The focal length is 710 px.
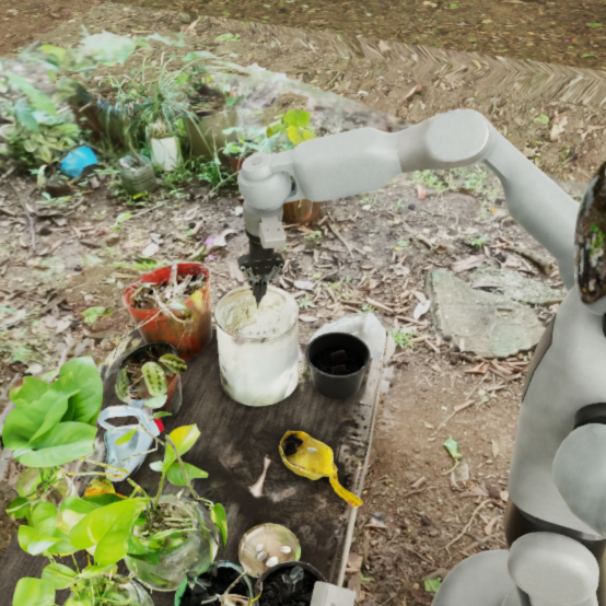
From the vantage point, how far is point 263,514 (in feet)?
4.479

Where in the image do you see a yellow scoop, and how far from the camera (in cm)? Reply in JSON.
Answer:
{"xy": [302, 462], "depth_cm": 145.7}

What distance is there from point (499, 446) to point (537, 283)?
0.932 meters

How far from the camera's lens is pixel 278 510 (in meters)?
1.372

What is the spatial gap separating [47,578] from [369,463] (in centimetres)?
141.1

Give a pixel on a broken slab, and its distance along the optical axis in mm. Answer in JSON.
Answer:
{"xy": [508, 318], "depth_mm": 2844}

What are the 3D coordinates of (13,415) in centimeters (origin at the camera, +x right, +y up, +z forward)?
(-50.5, -19.6, 124.0)

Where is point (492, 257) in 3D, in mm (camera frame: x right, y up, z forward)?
(852, 204, 3181)

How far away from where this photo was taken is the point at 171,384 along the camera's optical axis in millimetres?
1508

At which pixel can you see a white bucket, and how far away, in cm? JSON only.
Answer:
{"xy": [244, 372], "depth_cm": 151.2}

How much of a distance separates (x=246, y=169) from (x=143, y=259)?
6.683 ft

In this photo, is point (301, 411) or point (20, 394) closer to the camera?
point (20, 394)

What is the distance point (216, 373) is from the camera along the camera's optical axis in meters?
1.665

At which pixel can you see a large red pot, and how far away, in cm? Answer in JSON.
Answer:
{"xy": [182, 313], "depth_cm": 161.2}

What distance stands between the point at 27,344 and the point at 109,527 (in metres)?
1.897

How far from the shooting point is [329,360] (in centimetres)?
161.6

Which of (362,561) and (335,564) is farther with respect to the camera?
(362,561)

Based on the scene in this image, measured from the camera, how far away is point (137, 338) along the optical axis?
1.798m

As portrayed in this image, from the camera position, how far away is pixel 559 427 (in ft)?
3.207

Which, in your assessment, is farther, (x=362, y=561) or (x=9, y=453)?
(x=9, y=453)

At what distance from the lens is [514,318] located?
2844mm
